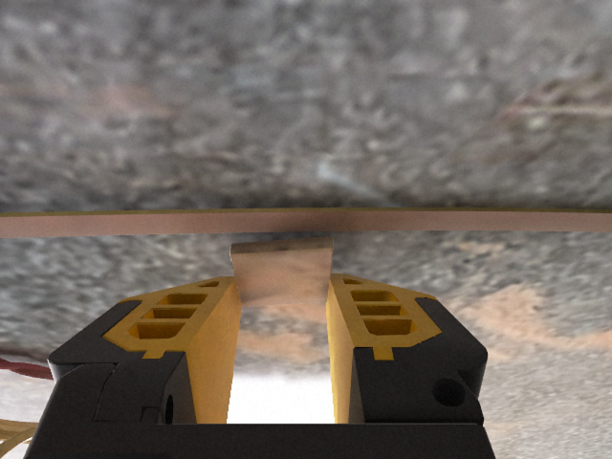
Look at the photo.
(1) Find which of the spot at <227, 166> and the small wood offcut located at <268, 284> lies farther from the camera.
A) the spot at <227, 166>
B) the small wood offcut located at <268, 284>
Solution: B)
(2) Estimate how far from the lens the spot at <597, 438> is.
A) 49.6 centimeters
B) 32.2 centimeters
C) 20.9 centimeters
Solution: B)
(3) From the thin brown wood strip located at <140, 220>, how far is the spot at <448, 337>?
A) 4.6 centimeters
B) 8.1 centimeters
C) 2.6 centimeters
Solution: B)
